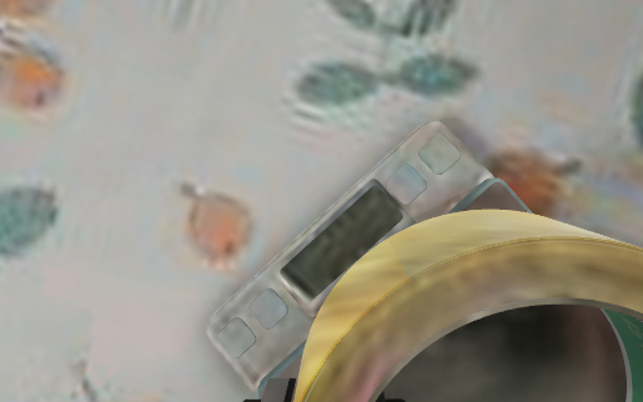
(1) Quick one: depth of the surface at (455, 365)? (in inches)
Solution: 5.7 in
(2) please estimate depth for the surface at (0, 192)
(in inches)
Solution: 6.5 in
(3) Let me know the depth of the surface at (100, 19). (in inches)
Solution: 6.4 in
